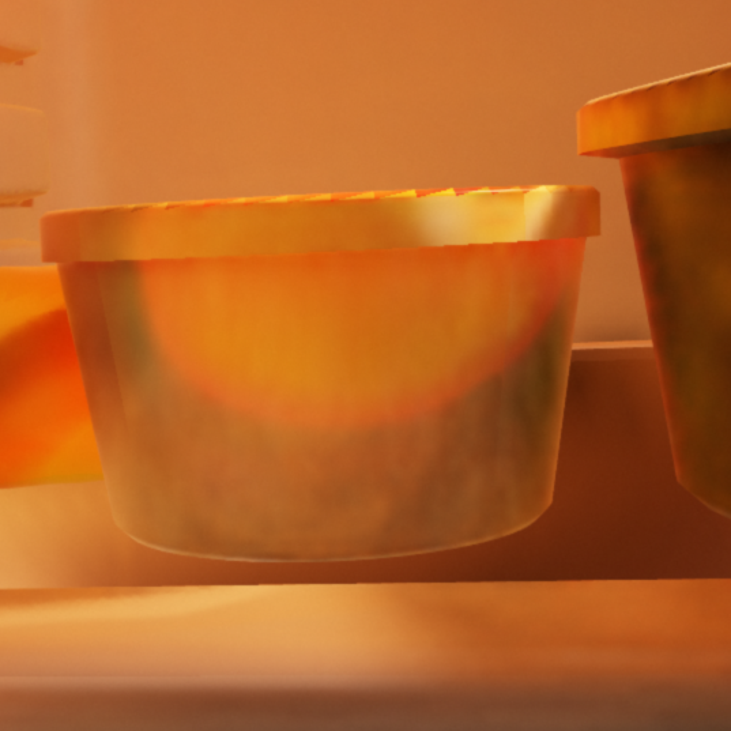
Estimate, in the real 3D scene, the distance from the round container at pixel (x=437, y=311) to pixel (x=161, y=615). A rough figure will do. 5 centimeters
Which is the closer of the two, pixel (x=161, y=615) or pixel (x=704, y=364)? pixel (x=161, y=615)
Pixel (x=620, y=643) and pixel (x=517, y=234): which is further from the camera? pixel (x=517, y=234)
